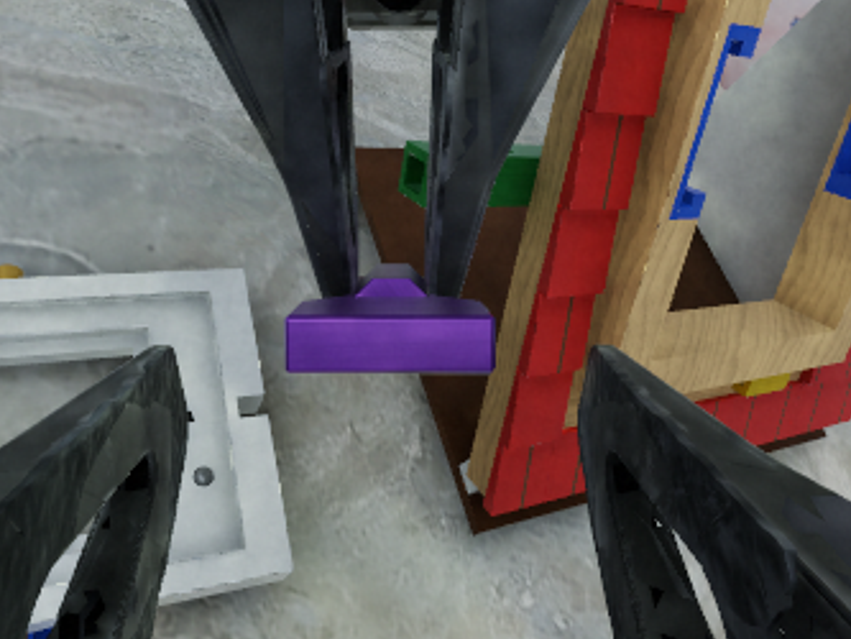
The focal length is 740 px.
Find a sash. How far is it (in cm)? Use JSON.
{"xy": [238, 492], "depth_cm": 23.6}
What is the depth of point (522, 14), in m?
0.09
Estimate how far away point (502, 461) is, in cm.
27.0
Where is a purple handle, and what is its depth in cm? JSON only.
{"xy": [402, 305], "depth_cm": 10.5}
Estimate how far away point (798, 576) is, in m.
0.05
